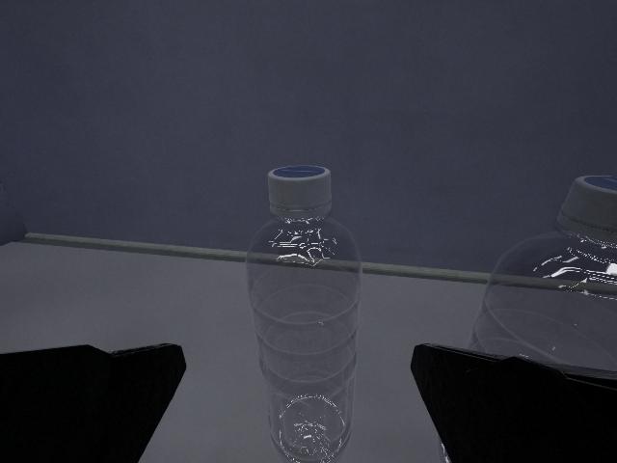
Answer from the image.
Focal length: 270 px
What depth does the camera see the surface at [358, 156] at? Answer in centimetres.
37.3 cm

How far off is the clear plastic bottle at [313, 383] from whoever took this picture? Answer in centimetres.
14.8 cm

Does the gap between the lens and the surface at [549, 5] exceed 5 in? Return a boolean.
true

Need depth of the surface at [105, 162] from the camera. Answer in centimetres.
45.7 cm

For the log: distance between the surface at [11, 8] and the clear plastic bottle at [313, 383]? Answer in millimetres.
624 mm

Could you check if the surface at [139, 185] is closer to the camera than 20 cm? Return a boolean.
false

